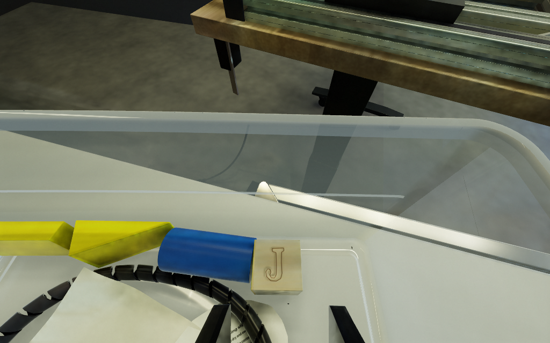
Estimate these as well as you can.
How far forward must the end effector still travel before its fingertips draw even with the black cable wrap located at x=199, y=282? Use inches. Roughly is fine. Roughly 2 inches
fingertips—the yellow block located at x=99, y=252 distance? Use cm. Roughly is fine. Roughly 13 centimeters
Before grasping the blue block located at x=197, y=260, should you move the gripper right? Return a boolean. False
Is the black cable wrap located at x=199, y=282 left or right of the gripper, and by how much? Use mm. 53 millimeters to the left
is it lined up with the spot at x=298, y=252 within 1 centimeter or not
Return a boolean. False
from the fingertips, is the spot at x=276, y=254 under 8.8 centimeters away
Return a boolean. True
